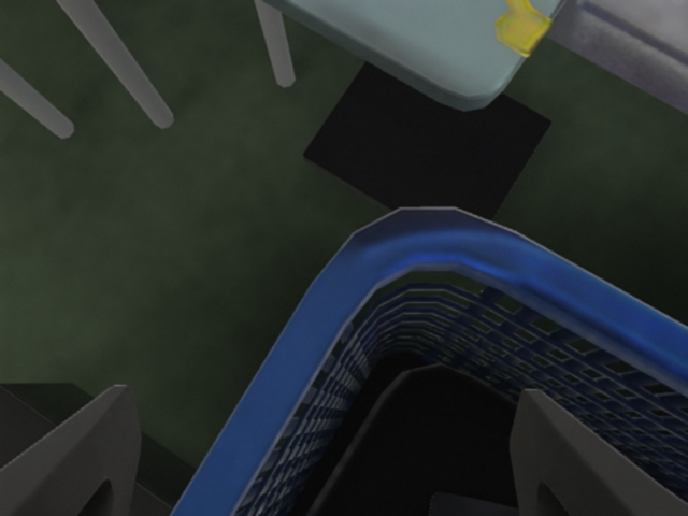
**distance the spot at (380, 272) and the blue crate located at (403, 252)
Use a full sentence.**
A straight line from the spot at (380, 272) to the blue crate located at (403, 252) would be 0.015 m long.

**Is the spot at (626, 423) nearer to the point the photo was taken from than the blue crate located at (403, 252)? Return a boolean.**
false

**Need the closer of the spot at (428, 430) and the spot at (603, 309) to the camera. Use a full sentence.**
Out of the spot at (428, 430) and the spot at (603, 309), closest to the camera is the spot at (603, 309).

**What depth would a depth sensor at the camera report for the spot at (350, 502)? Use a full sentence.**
The scene depth at the spot at (350, 502) is 0.464 m.

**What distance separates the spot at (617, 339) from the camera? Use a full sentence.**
The camera is separated from the spot at (617, 339) by 0.291 m.

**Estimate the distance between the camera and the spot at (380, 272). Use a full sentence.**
The photo places the spot at (380, 272) at a depth of 0.298 m.

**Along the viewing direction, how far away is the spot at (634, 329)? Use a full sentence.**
Looking through the camera, the spot at (634, 329) is about 0.290 m away.

